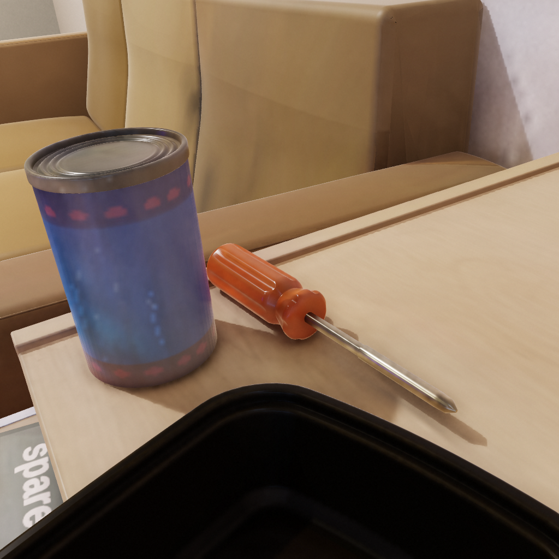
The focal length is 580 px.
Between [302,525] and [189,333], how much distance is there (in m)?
0.12

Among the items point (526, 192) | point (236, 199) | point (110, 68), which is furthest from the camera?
point (110, 68)

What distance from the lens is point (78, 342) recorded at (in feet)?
1.12

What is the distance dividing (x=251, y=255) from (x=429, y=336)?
11.8 cm

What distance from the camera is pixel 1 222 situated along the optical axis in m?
1.21

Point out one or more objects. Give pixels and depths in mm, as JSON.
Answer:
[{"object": "blue can", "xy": [126, 255], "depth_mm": 262}, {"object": "orange red screwdriver", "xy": [283, 304], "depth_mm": 316}]

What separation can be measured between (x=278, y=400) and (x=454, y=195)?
0.31m

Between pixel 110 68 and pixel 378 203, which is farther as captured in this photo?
pixel 110 68

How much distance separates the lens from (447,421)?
0.26m

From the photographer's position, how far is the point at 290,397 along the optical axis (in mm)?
222

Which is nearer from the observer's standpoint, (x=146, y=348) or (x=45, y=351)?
(x=146, y=348)

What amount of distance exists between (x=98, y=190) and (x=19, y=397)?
0.30 m

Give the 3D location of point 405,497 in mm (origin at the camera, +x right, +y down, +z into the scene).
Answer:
(43, 74, 197)

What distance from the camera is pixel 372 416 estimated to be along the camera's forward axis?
207mm

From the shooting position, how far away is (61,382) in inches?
12.17

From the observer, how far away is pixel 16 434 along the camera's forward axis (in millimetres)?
321

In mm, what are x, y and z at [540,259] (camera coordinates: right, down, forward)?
(172, -13, 383)

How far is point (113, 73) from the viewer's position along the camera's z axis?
169.8 centimetres
